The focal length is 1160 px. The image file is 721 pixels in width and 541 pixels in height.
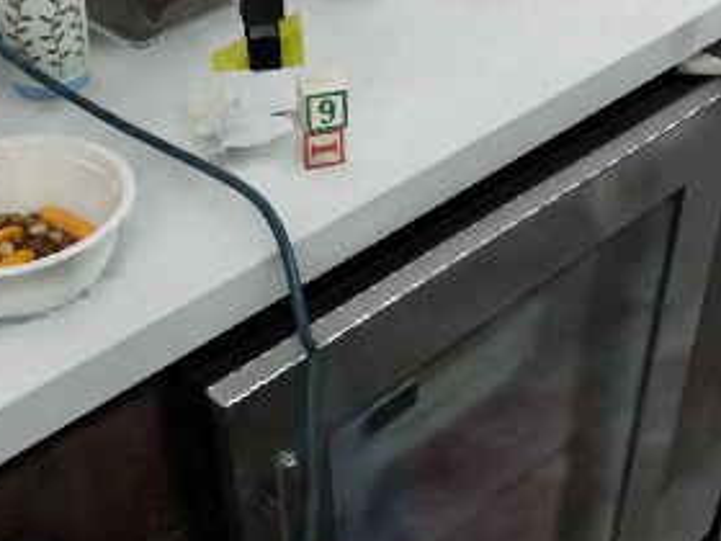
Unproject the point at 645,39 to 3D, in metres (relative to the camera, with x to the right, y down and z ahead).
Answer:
(0.238, -0.192, 0.984)

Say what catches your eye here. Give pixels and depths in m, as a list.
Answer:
- white bowl (16, 181): 0.770 m
- paper cup (42, 11): 0.863 m
- fridge door (426, 511): 0.986 m

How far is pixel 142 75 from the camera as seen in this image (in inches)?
37.40

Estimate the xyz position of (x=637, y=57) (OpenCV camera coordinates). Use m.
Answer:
(0.231, -0.177, 0.979)

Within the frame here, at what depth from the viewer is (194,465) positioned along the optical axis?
2.634 ft

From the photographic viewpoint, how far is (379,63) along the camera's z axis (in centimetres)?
96.0

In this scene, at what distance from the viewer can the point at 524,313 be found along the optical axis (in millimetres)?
958

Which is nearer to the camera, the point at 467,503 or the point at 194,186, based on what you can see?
the point at 194,186

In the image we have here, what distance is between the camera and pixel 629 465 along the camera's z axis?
1.278 meters

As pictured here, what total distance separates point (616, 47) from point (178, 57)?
36.4 cm

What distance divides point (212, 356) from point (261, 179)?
137 mm

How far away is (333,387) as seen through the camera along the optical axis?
0.789 m

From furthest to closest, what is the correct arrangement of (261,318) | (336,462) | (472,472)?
(472,472) > (336,462) > (261,318)

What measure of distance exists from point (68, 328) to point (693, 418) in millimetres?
1027

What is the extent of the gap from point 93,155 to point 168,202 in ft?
0.227

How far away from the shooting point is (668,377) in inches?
48.49

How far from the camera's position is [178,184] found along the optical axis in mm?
820

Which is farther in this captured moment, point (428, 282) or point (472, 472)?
point (472, 472)
